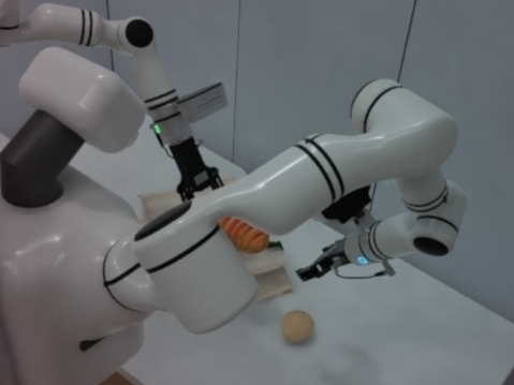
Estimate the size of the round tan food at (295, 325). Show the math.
True size ≈ 6.2 cm
Edge pixels: (281, 325), (314, 325)
Apparent size = 314 - 281 = 33 px
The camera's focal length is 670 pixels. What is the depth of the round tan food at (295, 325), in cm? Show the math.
Depth = focal length * true size / apparent size = 670 * 6.2 / 33 = 125.9 cm
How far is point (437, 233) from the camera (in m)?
0.836
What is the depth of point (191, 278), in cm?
59.9
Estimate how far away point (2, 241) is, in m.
0.688
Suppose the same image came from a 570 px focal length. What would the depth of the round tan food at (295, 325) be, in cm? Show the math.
Depth = focal length * true size / apparent size = 570 * 6.2 / 33 = 107.1 cm
